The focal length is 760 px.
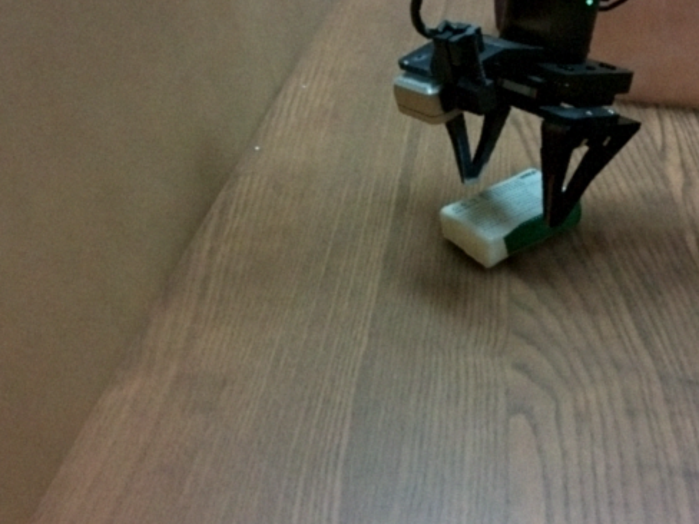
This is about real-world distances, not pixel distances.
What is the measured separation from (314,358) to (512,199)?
0.181m

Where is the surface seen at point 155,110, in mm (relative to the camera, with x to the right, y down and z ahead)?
(-144, -112, 569)

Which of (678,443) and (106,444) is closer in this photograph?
(678,443)

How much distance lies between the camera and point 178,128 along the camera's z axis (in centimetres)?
60.3

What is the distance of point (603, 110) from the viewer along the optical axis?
45.3cm

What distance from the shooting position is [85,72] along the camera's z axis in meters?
0.486

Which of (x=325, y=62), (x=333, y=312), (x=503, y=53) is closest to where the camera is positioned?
(x=503, y=53)

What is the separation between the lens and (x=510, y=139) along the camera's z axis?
66.6cm

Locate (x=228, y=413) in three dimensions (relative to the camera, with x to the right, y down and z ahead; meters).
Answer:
(-0.071, 0.088, 0.446)

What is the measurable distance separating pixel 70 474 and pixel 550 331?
28.9 centimetres

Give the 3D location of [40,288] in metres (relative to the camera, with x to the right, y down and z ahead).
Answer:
(-0.172, 0.015, 0.428)

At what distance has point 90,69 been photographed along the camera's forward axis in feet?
1.615

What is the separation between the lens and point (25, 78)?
429 millimetres

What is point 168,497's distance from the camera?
402 millimetres

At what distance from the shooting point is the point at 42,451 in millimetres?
419

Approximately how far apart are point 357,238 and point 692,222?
23.9cm

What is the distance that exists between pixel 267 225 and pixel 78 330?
19.4 centimetres

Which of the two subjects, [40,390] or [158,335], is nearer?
[40,390]

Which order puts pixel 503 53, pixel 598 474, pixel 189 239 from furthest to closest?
pixel 189 239
pixel 503 53
pixel 598 474

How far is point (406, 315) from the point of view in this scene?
49.2 centimetres

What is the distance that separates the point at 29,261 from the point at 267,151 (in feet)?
1.102

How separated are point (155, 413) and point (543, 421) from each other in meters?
0.225

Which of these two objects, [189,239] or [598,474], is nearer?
[598,474]
